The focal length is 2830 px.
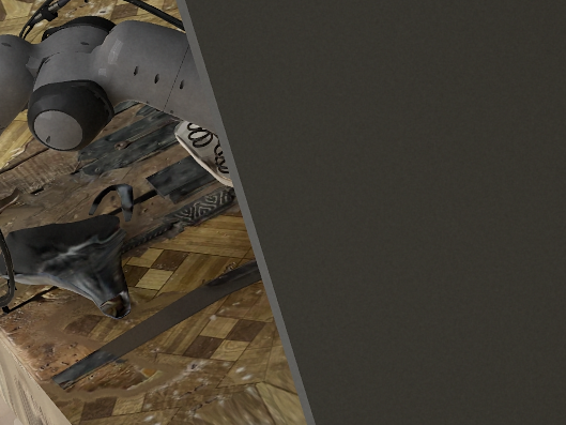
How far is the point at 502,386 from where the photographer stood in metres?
3.280

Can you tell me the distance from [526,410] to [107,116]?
794mm

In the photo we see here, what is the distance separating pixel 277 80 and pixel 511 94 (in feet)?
0.981

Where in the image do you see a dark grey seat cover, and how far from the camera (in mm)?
(73,262), 4295 mm

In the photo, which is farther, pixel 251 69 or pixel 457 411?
pixel 457 411

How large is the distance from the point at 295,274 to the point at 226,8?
1.124ft

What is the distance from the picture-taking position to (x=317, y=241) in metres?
3.060

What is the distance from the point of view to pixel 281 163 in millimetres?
2992

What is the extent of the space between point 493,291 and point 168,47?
0.744m

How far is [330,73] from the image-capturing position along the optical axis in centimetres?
297.0

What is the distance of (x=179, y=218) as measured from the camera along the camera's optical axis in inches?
170.48

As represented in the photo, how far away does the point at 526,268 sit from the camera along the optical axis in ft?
10.558

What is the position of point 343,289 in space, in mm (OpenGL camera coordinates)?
(67, -84, -3106)

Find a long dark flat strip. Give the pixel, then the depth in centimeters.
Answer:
(244,276), 417.2 centimeters

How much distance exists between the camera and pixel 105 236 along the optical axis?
433.3 cm

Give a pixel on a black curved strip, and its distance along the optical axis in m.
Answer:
(127, 193), 4.416 m

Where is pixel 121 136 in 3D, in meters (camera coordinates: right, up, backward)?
(-0.260, 0.122, -4.559)

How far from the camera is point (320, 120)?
2991 mm

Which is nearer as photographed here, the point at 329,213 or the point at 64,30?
the point at 329,213

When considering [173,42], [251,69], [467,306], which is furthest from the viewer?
[173,42]
